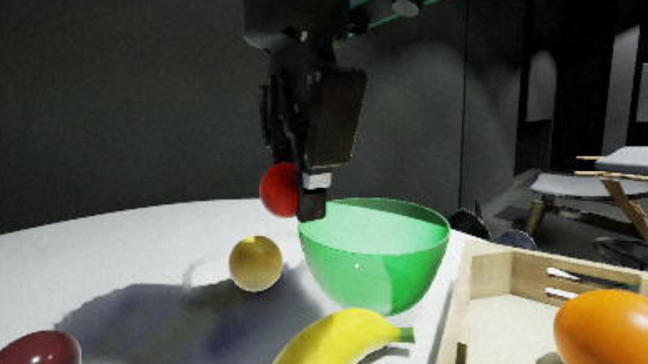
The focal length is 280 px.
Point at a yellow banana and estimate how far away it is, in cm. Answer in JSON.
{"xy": [356, 339], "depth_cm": 19.3}
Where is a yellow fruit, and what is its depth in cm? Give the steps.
Position in the image: (261, 266)
Endpoints: (228, 263), (282, 263)
Size in pixels = 282 - 228 = 54 px
True size: about 5.7 cm
Distance = focal length * true size / size in pixels = 280 * 5.7 / 54 = 29.6 cm
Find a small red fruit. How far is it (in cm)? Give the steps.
Position in the image: (271, 196)
Endpoints: (278, 163), (278, 217)
Size in pixels = 217 - 163 = 54 px
True size: about 3.9 cm
Distance = focal length * true size / size in pixels = 280 * 3.9 / 54 = 20.2 cm
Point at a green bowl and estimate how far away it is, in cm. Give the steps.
Position in the image: (351, 266)
Endpoints: (299, 239), (438, 268)
Size in pixels = sqrt((438 - 299)^2 + (268 - 239)^2) = 142 px
True size: about 12.1 cm
Distance = focal length * true size / size in pixels = 280 * 12.1 / 142 = 23.9 cm
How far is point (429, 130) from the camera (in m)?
1.813
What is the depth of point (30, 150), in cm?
62.6
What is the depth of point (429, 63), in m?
1.740
